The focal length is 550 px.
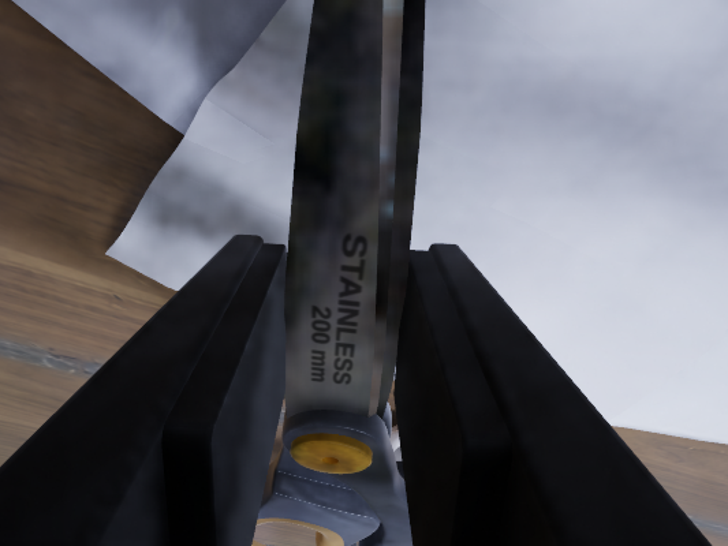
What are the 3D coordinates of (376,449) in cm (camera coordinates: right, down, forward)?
(0.2, 3.1, 9.7)

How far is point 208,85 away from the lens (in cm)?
15.7

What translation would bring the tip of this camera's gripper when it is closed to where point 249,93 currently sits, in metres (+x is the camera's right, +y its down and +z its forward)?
(-0.027, -0.054, 0.066)

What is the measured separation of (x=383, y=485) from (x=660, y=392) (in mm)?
237

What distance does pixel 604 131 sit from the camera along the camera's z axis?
0.159 metres

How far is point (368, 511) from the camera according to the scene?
12.6 cm

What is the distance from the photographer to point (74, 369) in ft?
0.942

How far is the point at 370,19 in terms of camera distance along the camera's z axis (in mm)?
41

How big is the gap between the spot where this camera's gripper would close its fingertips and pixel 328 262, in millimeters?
15

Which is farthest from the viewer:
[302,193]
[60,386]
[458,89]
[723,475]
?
[723,475]

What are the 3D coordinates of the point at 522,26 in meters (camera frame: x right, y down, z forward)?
(0.032, -0.050, 0.112)

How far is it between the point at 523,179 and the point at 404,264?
0.114 m

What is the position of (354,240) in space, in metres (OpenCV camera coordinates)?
(-0.001, -0.004, 0.060)

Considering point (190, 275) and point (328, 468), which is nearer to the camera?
point (328, 468)

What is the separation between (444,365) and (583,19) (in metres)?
0.101

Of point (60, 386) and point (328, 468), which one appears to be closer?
point (328, 468)

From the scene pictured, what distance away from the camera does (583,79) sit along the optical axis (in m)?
0.133

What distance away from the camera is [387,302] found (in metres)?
0.071

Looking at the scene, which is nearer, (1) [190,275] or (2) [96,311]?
(1) [190,275]

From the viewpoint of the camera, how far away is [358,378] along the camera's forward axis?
83 mm

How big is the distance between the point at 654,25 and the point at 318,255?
0.358 feet

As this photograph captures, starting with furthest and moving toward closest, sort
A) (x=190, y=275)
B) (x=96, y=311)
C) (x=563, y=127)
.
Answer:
(x=96, y=311) > (x=190, y=275) > (x=563, y=127)

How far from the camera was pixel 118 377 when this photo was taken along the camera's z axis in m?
0.037

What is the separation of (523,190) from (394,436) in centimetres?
17.4

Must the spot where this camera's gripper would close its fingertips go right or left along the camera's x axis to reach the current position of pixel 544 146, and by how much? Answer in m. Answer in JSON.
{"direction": "right", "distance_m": 0.054}

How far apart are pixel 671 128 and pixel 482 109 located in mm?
71

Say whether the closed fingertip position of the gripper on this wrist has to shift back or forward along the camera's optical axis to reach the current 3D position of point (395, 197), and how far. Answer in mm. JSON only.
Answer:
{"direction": "back", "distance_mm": 19}
